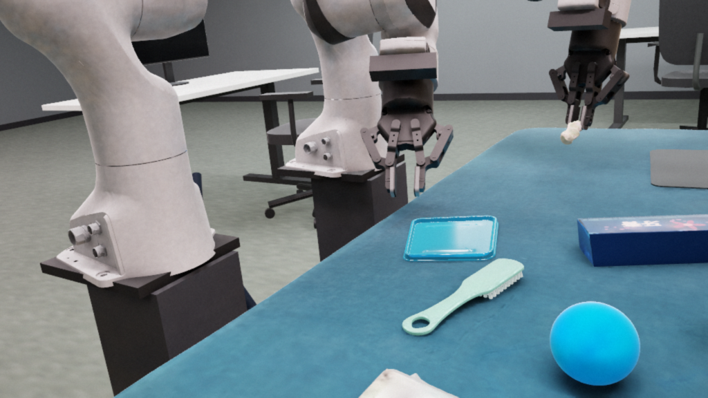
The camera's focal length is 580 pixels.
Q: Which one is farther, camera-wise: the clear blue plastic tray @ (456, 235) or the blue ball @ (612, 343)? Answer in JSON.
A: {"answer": "clear blue plastic tray"}
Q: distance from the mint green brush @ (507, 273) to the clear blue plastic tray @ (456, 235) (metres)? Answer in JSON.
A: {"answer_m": 0.155}
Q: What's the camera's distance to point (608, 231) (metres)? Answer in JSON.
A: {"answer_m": 0.642}
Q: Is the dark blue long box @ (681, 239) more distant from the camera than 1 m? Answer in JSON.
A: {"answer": false}
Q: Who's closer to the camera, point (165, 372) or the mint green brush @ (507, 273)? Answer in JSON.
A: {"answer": "point (165, 372)"}
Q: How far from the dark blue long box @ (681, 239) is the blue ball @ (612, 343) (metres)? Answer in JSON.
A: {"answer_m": 0.272}
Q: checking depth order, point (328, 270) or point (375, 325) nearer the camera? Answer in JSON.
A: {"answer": "point (375, 325)"}
